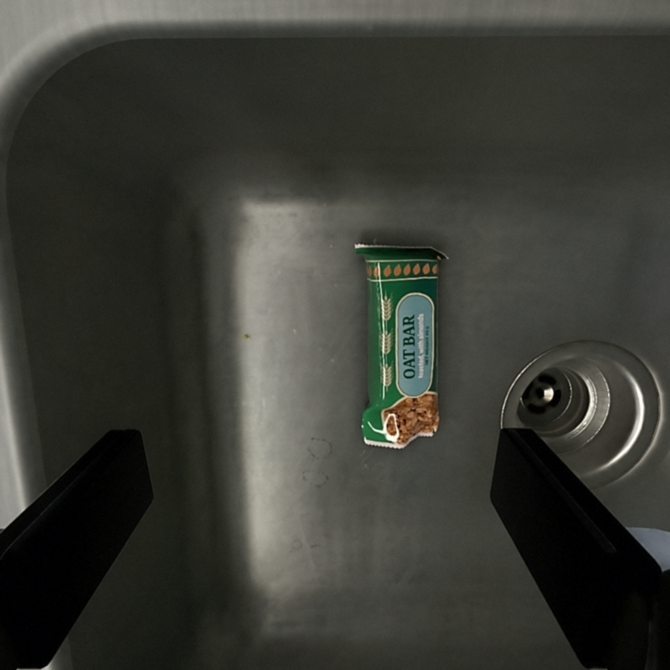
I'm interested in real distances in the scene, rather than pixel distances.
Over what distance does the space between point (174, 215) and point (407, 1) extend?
15.7cm

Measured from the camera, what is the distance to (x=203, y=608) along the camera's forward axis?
0.253 meters

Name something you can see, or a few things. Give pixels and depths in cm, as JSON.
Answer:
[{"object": "green snack packet", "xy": [406, 419], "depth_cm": 24.0}]

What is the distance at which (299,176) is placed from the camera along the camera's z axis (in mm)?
210

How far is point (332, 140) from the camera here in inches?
7.10

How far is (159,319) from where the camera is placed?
0.208 meters

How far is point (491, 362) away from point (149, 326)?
0.714 feet

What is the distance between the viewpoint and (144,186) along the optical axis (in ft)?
0.595

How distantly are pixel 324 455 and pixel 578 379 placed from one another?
8.44 inches

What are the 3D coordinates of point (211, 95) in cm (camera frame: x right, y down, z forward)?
(-4.9, -9.4, 14.2)

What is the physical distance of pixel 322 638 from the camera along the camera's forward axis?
0.263m

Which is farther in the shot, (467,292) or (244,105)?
(467,292)

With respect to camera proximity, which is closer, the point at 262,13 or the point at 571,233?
the point at 262,13

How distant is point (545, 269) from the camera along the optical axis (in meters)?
0.237

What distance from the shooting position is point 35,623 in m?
0.055

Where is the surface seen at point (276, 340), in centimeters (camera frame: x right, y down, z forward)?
(-3.9, 0.4, 24.3)

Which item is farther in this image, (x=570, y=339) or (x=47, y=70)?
(x=570, y=339)

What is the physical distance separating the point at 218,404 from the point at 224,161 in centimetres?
15.0
